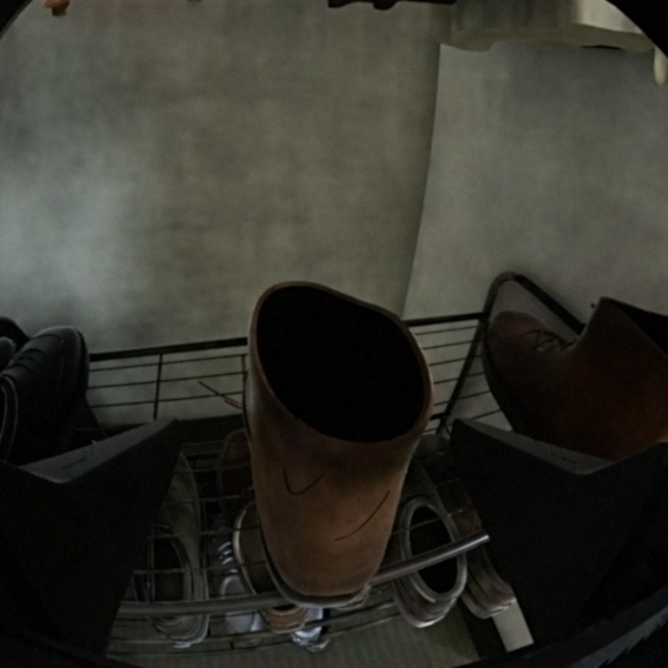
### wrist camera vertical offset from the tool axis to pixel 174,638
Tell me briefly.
0.322 meters down in the wrist view.

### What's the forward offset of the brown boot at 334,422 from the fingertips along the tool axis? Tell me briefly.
I'd say 0.169 meters.

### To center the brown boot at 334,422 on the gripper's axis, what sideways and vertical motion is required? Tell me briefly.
The gripper should go 0.026 meters right and 0.077 meters down.

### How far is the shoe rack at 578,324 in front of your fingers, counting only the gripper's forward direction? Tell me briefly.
Looks like 0.212 meters.

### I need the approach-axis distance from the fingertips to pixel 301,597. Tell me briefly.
Looks like 0.040 meters.

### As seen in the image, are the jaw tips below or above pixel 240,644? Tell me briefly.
The jaw tips appear above pixel 240,644 in the image.

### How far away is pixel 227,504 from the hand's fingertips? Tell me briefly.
I'd put it at 0.346 meters.

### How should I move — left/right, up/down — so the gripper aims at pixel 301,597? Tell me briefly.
Approximately 0.002 meters left and 0.135 meters down.

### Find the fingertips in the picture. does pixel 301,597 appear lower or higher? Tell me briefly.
In the picture, pixel 301,597 appears lower than the fingertips.

